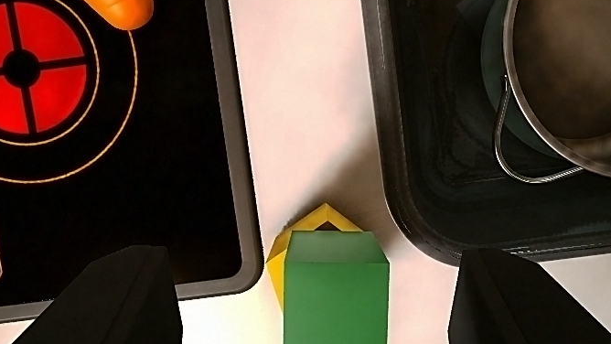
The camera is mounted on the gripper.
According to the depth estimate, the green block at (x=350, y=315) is 115 mm from the camera.
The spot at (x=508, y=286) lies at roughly 71 mm from the camera.
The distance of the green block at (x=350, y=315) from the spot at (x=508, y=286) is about 52 mm.
